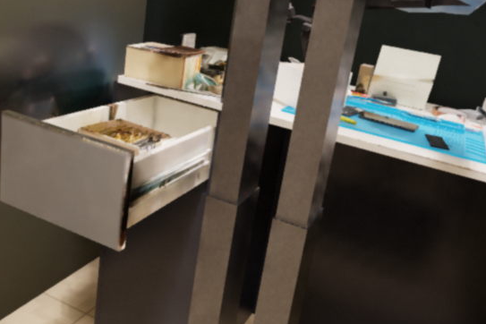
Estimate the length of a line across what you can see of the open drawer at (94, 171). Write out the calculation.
Actual size ≈ 44.8 cm
Edge pixels: (1, 169), (209, 174)
Apparent size = √((209 - 1)² + (174 - 169)²) = 208 px
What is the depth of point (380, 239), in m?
1.580
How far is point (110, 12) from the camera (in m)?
1.722
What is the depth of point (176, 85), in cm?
119.6
